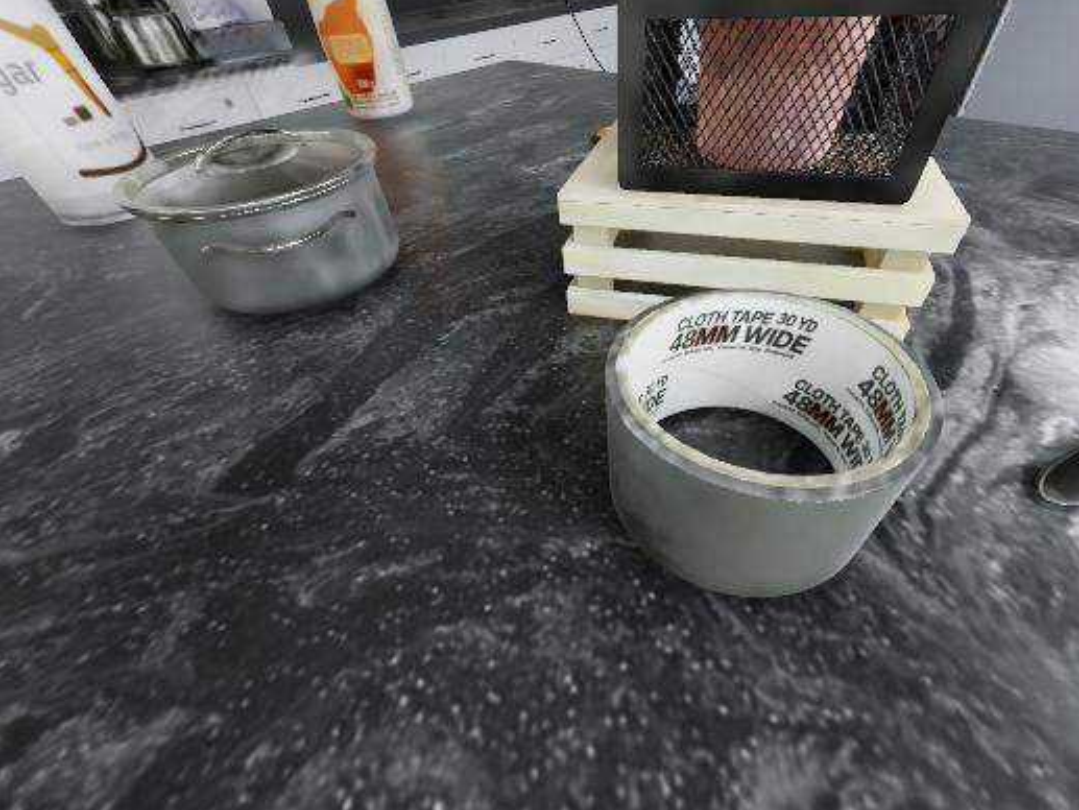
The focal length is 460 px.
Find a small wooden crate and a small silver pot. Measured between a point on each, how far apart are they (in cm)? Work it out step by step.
Small wooden crate: at (875, 226), depth ≈ 17.1 cm
Small silver pot: at (328, 251), depth ≈ 23.2 cm
Gap across the image ≈ 24.1 cm
Depth gap = 23.2 - 17.1 = 6.1 cm
Straight-line distance = √(gap across the image² + depth gap²) = √(24.1² + 6.1²) = 24.9 cm
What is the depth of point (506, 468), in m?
0.17
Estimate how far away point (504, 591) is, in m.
0.14
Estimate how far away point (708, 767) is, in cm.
10.8
